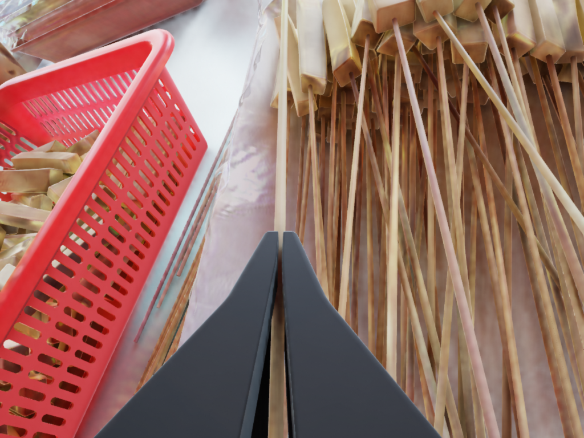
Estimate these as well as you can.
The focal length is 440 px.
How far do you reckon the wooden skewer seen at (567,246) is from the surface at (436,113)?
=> About 6.4 inches
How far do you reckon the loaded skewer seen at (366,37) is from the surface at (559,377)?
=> About 7.8 inches
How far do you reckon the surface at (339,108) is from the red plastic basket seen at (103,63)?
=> About 8.5 inches
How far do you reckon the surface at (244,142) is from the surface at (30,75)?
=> About 11.1 inches
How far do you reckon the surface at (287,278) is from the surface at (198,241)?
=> About 10.6 inches
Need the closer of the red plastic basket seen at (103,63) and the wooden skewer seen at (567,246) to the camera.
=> The wooden skewer
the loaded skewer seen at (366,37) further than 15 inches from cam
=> No
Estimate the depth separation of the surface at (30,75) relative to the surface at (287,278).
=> About 13.7 inches
